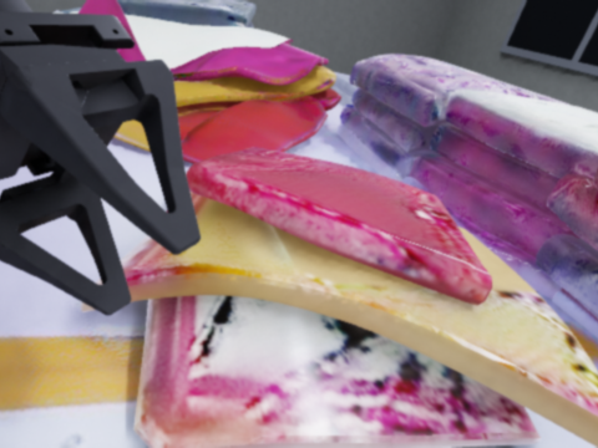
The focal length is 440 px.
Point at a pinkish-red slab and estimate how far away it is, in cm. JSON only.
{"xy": [344, 208], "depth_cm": 30.9}
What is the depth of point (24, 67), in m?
0.138
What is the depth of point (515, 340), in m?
0.272
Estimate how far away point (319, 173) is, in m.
0.355
